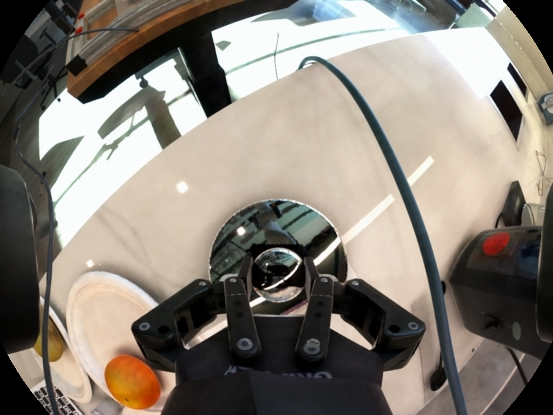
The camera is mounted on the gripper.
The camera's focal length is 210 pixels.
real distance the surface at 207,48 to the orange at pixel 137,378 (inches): 24.7
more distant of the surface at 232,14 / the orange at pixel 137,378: surface at 232,14
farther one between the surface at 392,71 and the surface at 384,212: surface at 392,71
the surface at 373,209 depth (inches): 8.9
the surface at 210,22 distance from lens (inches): 12.2
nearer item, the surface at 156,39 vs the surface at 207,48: surface at 156,39
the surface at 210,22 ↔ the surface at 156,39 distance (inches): 4.7
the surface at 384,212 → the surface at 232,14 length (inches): 19.2
